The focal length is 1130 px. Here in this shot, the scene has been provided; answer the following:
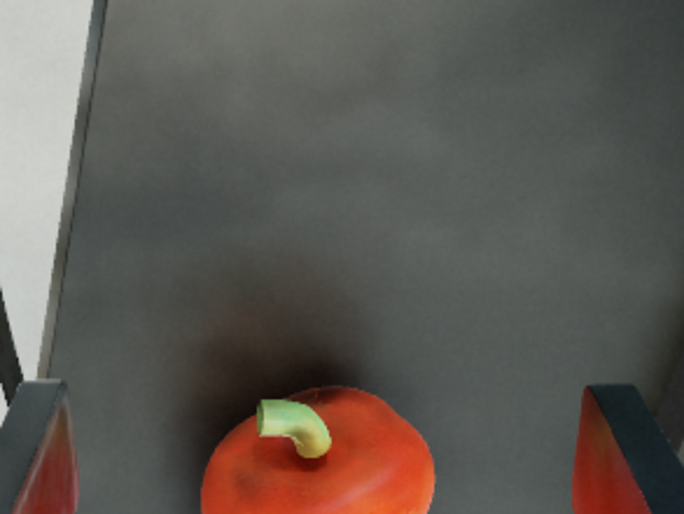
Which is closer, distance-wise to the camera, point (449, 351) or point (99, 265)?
point (99, 265)

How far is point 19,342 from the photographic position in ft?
3.35

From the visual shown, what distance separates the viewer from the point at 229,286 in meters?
0.25

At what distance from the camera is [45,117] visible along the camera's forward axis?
0.94 m

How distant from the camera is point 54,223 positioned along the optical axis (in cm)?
98.3

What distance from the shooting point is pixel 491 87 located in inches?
9.78

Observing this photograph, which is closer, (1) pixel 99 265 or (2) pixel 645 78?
(1) pixel 99 265

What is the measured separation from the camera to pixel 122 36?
0.714 ft

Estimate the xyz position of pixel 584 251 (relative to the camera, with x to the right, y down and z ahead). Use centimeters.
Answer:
(5.9, -0.1, 27.6)

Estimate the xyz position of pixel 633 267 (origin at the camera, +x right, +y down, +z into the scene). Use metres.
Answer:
(0.073, 0.003, 0.283)

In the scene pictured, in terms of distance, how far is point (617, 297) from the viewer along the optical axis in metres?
0.29

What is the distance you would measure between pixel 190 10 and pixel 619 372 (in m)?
0.15

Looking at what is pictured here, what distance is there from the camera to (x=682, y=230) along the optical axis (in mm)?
283

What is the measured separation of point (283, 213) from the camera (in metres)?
0.24

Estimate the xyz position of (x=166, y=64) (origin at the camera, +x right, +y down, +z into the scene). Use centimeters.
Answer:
(-3.5, -3.8, 22.3)

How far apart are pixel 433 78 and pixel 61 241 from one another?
87 millimetres

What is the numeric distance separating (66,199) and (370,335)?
77mm

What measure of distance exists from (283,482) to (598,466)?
0.09 metres

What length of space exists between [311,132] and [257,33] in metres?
0.03

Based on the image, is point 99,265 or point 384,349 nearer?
point 99,265

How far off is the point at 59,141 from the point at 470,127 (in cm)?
75.6
